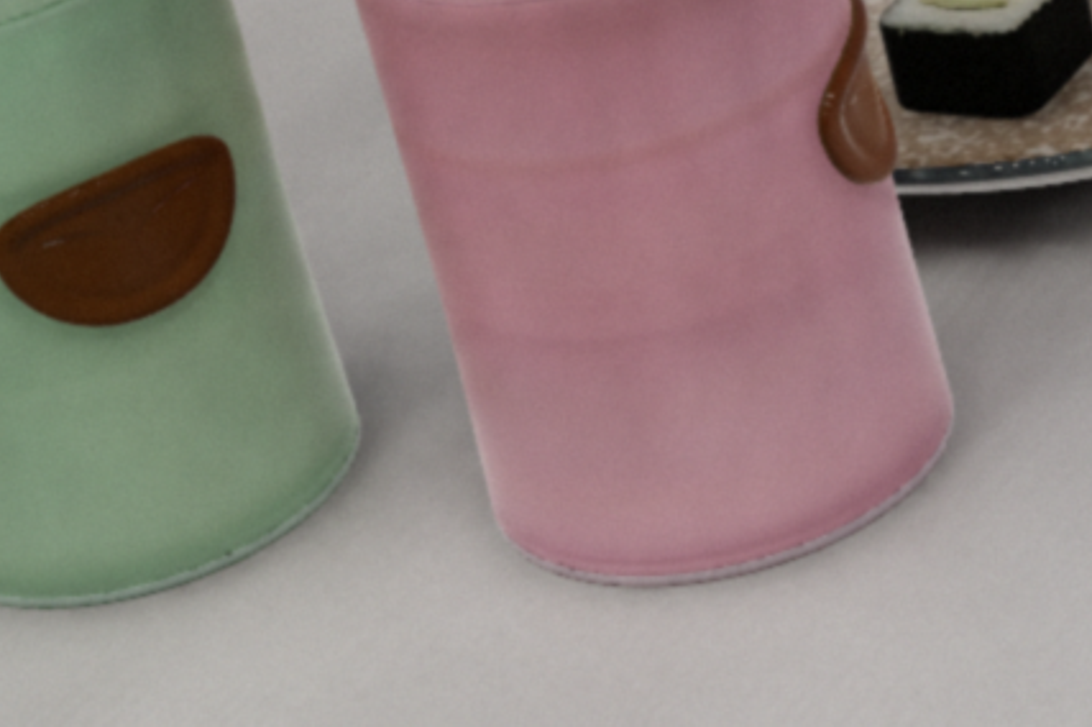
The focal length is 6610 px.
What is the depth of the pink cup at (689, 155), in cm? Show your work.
Real span: about 10.5 cm
Opposite edges: (422, 229), (884, 102)
Apparent span = sqrt((884 - 422)^2 + (229 - 102)^2) = 479 px
Depth = focal length * real span / apparent span = 6610 * 10.5 / 479 = 144.9 cm
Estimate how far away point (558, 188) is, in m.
1.406
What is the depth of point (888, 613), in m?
1.420
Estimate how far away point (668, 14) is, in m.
1.389
